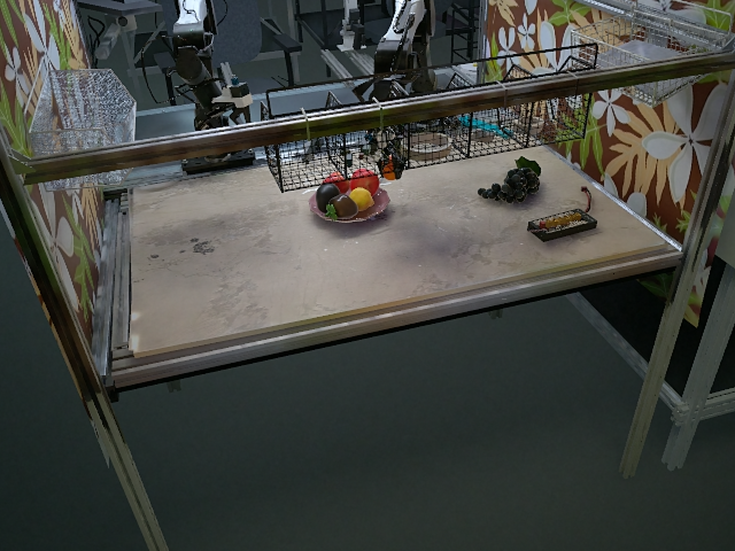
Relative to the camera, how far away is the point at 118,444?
116.7cm

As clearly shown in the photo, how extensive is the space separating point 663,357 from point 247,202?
105.5 centimetres

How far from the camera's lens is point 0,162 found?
850mm

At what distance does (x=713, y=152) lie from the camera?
3.999 feet

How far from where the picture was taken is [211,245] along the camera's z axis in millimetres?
1419

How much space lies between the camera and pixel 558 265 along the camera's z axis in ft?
4.245

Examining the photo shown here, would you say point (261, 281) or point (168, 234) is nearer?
point (261, 281)

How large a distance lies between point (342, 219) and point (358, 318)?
0.331 metres

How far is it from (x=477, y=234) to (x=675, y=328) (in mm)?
503

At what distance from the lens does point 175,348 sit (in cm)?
114.3

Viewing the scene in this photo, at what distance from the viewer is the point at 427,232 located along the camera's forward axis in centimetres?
142.3

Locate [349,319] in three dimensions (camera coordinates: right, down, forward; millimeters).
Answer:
(-34, 84, 1210)

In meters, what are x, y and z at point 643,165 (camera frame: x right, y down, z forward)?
(0.628, -0.250, 1.466)

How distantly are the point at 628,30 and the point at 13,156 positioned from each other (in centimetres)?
124.7

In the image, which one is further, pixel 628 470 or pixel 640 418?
pixel 628 470

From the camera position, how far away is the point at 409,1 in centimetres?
145.7

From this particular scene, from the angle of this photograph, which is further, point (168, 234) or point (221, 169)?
point (221, 169)
